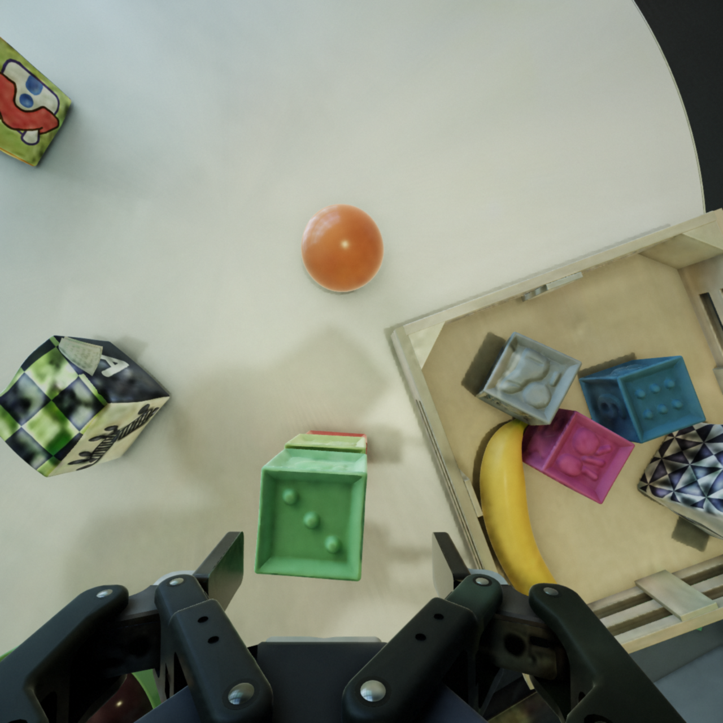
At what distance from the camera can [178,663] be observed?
9.1 cm

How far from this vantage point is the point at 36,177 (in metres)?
0.36

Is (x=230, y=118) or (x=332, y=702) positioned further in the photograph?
(x=230, y=118)

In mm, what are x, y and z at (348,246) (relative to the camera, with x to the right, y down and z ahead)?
(-10, -89, 286)

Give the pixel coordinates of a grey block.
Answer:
[515,377]

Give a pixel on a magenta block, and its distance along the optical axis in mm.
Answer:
(570, 453), 291 mm

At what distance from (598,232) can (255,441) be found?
1.256ft

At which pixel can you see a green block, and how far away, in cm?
(296, 516), 19.0 cm

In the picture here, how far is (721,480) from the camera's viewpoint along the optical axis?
0.27 meters

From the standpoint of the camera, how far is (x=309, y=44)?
366mm

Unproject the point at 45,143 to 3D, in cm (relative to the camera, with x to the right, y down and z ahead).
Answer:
(-30.6, -21.1, 35.8)

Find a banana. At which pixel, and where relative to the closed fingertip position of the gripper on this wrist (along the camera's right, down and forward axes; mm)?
[525,570], offset (143, 87, 130)

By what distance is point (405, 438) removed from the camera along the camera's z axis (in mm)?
349

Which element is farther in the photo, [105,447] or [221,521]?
[221,521]

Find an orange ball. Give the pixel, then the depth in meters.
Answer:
(345, 261), 0.290 meters

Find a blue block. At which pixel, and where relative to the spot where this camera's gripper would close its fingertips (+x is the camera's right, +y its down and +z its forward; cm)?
(660, 400), offset (24.6, -5.2, 12.1)

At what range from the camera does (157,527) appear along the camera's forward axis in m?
0.35

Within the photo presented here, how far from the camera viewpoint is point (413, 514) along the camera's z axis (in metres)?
0.35

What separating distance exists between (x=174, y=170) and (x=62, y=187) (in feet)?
0.37

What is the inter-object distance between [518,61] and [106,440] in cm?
51.0

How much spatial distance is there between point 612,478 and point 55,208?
0.56 m

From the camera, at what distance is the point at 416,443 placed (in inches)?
13.72
